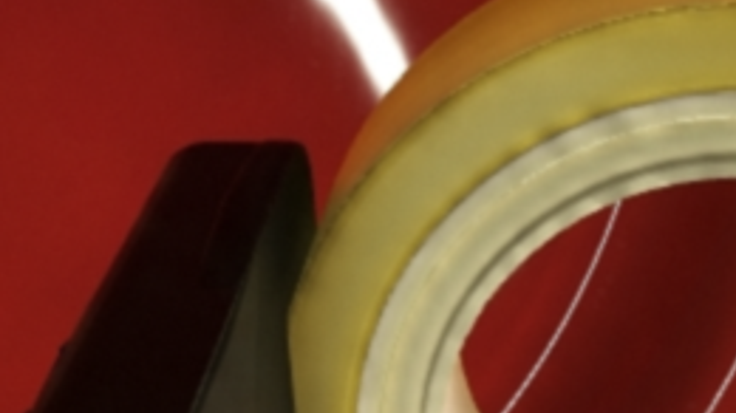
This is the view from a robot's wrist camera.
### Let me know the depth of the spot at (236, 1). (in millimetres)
Maybe 157 mm.

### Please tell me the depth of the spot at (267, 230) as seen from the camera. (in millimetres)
80 mm or so.

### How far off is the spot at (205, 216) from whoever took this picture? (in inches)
Roughly 3.1 in.

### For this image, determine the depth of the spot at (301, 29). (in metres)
It's 0.158 m away.

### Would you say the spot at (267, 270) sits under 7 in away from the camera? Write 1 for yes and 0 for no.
1

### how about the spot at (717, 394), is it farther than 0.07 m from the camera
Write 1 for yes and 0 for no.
1

